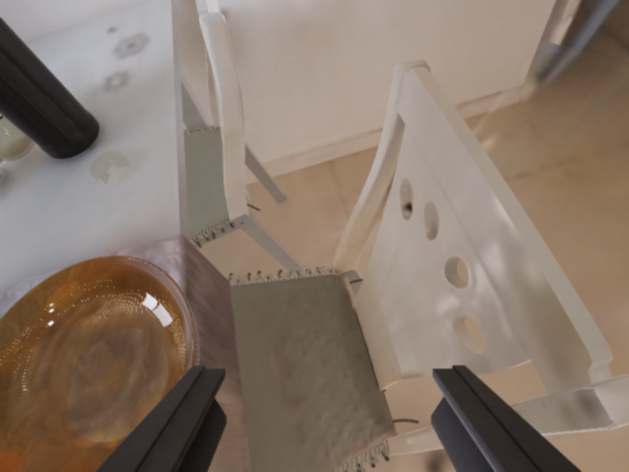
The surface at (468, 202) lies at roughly 322 mm from the camera.
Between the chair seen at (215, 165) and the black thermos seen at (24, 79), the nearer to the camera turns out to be the black thermos.
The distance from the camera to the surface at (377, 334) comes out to 627 mm.
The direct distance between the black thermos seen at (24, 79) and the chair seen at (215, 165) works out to 493 mm.
